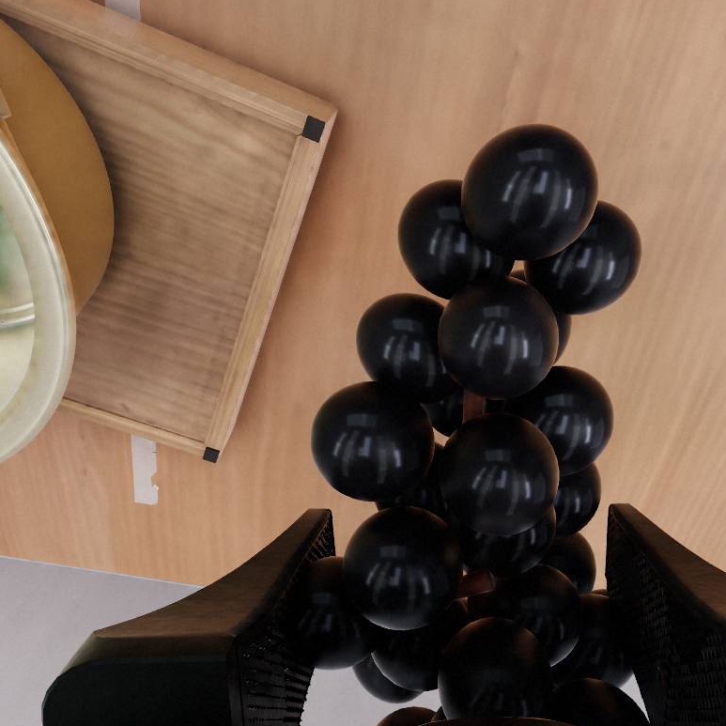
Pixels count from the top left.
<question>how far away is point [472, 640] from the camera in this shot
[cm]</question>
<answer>11.5</answer>
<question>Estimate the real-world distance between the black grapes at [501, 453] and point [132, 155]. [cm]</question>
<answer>18.2</answer>
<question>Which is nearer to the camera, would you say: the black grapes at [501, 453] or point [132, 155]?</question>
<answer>black grapes at [501, 453]</answer>
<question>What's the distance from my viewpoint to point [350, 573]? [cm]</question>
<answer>11.1</answer>
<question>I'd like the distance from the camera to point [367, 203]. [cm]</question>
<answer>24.8</answer>
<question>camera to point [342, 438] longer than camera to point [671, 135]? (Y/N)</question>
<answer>N</answer>
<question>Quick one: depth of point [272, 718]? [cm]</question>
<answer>11.4</answer>
